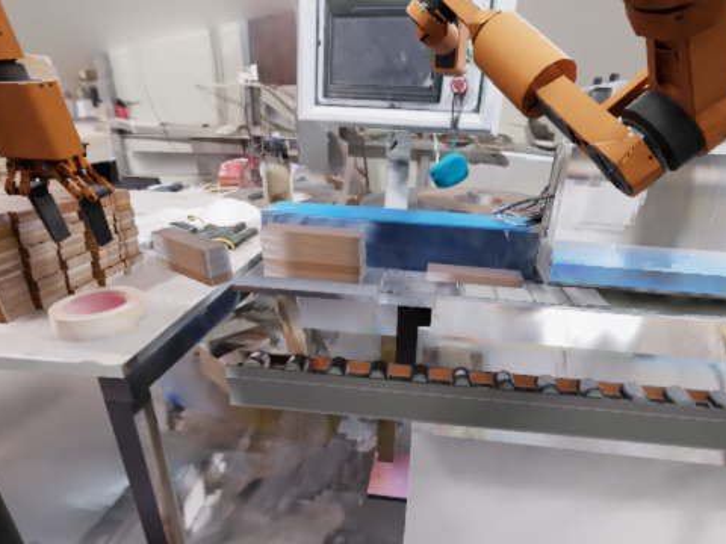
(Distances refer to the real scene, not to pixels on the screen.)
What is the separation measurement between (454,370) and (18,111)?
56.3 centimetres

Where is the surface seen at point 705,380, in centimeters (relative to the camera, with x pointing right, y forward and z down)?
(58.3, 59.9, 18.4)

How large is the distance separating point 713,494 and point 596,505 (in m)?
0.23

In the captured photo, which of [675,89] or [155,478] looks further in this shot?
[155,478]

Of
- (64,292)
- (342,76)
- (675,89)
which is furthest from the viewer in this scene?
(342,76)

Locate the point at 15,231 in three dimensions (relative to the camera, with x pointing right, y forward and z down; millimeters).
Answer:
(-488, 617, -57)

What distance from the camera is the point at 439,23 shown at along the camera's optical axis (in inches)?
17.80

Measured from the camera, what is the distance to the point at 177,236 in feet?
2.58

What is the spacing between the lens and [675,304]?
62.0cm

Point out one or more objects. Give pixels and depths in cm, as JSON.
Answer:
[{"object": "brown block", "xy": [204, 245], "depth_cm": 74.0}, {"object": "grey roller rail", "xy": [658, 410], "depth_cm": 40.4}, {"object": "blue guide cover", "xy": [406, 215], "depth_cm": 77.5}]

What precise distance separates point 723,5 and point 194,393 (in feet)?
5.99

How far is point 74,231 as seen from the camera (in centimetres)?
68.6

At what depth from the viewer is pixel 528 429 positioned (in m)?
0.44

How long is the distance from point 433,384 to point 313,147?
2081mm

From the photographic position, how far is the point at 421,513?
90.4 cm

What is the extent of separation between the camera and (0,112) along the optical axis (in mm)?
473

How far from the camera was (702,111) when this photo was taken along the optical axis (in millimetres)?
243
